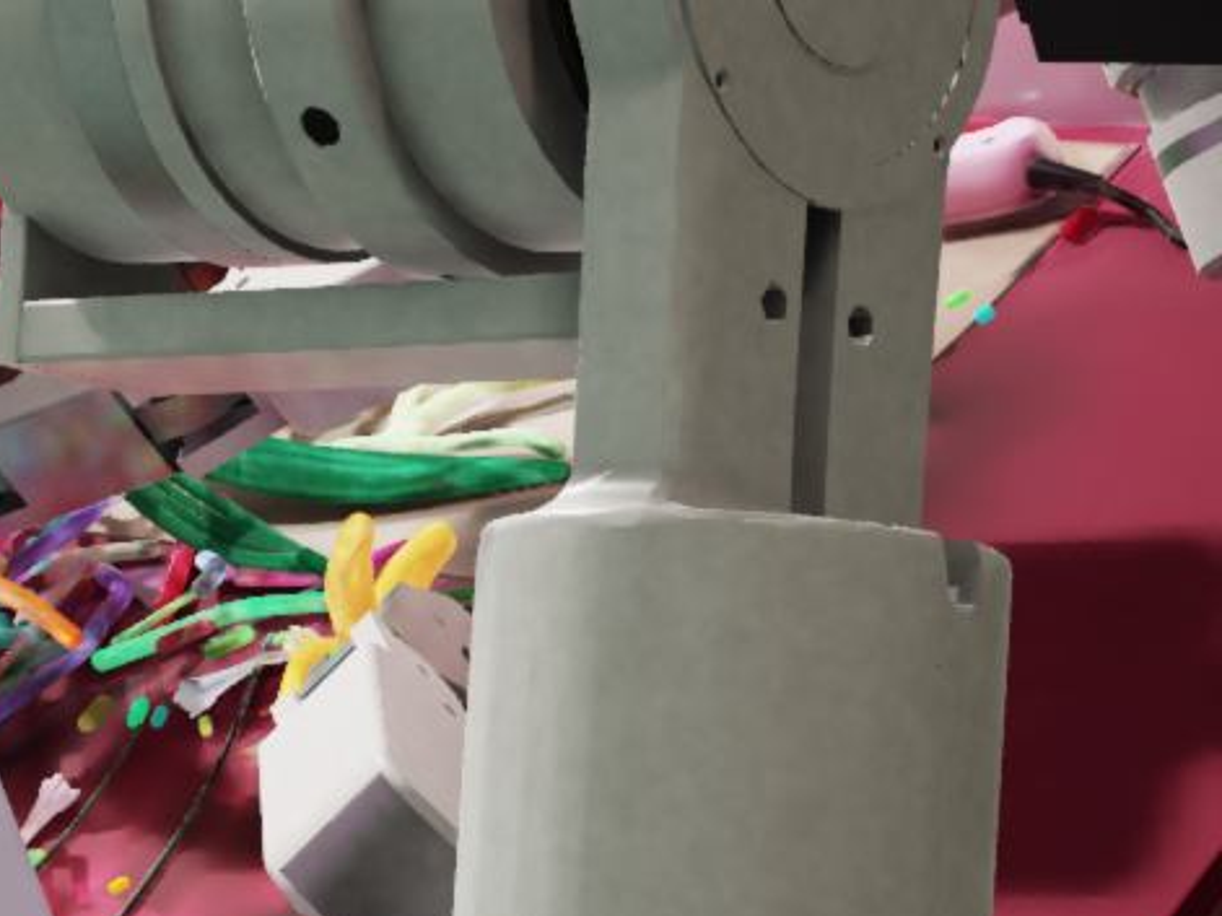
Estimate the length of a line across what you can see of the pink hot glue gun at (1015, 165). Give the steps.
Physical size ≈ 2.7 cm
Opposite edges: (1006, 122), (1025, 207)
Size in the image = √((1025 − 1006)² + (207 − 122)²) = 87 px
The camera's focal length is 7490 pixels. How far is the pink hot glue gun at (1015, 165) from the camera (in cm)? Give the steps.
Distance from the camera = focal length × physical size / size in the image = 7490 × 2.7 / 87 = 232.4 cm
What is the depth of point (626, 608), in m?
1.265
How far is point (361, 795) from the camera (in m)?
1.736
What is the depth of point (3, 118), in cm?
137.5
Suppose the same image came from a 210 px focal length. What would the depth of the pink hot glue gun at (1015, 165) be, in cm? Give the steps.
Distance from the camera = focal length × physical size / size in the image = 210 × 2.7 / 87 = 6.5 cm
